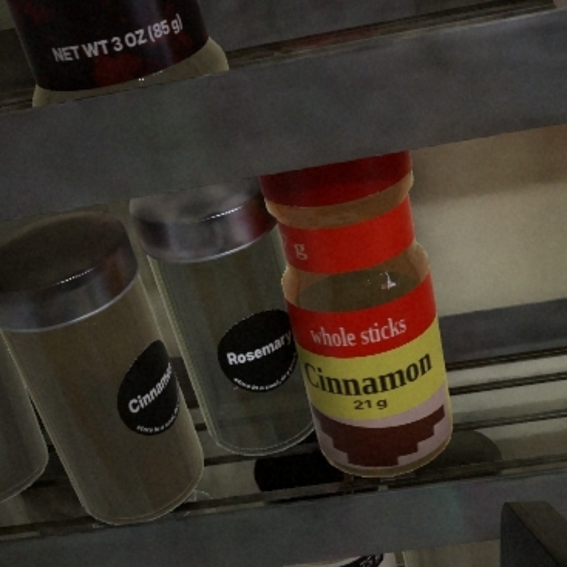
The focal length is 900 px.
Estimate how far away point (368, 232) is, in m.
0.246
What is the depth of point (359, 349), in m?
0.258
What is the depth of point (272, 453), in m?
0.309
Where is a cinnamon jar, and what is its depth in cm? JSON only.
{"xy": [141, 454], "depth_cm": 27.4}
